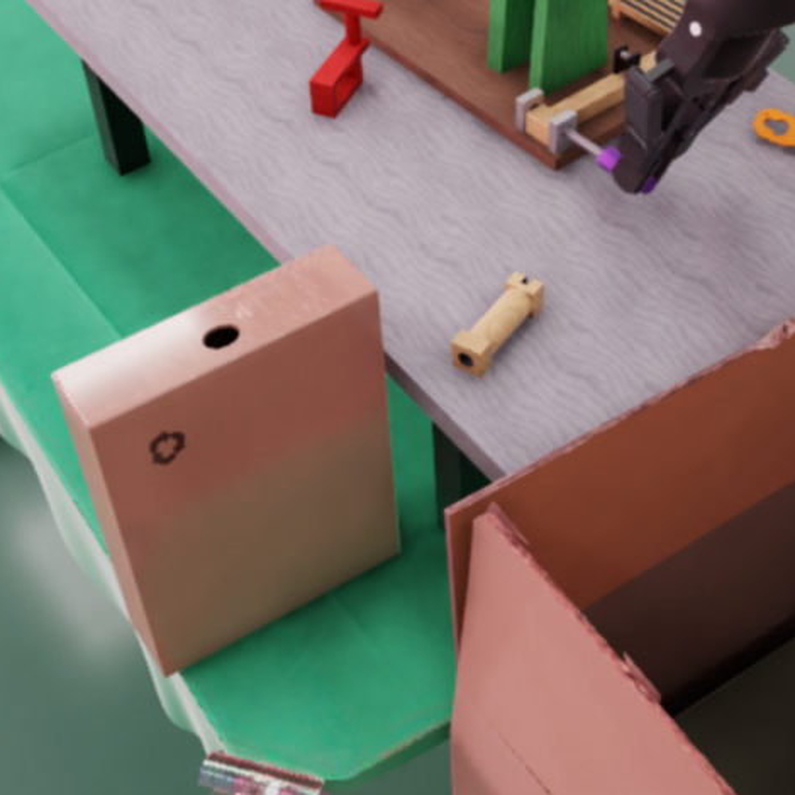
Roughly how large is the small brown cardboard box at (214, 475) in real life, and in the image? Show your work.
Actual span ≈ 18.3 cm
Edge pixels: (101, 528), (386, 396)
Span in the image = √((386 − 101)² + (528 − 396)²) = 314 px
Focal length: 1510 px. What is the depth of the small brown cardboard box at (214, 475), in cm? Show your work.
Distance from the camera = focal length × actual span ÷ span in the image = 1510 × 18.3 ÷ 314 = 88.0 cm
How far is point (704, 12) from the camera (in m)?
0.807
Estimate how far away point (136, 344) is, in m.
0.823
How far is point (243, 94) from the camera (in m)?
1.089
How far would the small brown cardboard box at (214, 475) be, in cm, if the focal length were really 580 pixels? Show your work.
Distance from the camera = focal length × actual span ÷ span in the image = 580 × 18.3 ÷ 314 = 33.8 cm
